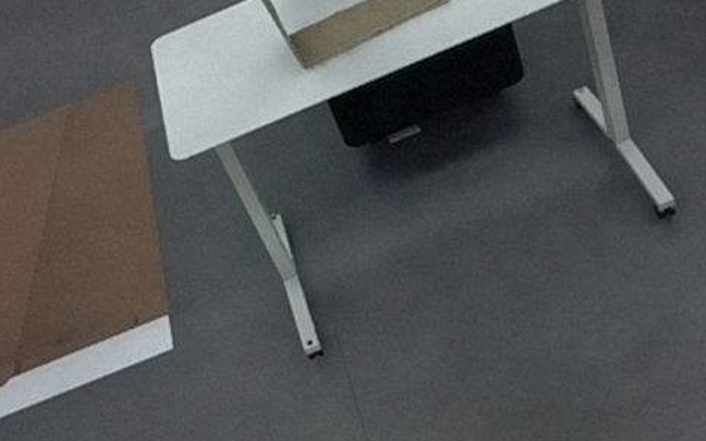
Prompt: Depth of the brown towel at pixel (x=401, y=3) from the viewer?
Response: 8.8 feet

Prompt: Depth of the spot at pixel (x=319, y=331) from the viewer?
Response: 10.2 feet

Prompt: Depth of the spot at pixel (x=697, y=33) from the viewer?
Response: 11.6 feet

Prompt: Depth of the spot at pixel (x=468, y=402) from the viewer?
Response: 9.2 feet

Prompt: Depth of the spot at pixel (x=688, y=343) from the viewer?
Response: 8.9 feet

